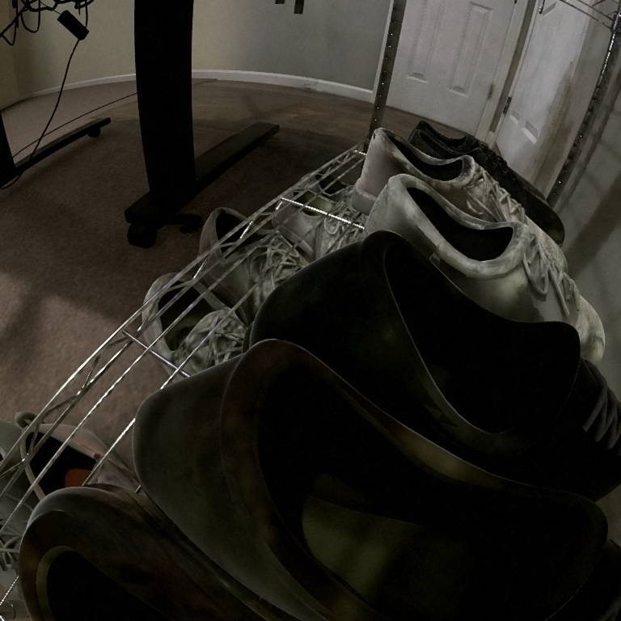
Query: Depth-wise, the wire shoe rack near (397, 4) or the spot at (90, 460): which comes first? Tell me briefly.
Result: The spot at (90, 460), by the look of it.
Query: Depth-wise, the spot at (509, 420) or the spot at (303, 126): which comes first? Tell me briefly.
Result: The spot at (509, 420), by the look of it.
Query: Depth-wise, the spot at (534, 382) or the spot at (517, 196): which comes first? Tell me briefly.
Result: The spot at (534, 382), by the look of it.
Query: Depth-wise, the spot at (462, 69) or the spot at (83, 401): which comes first? Tell me briefly.
Result: The spot at (83, 401), by the look of it.
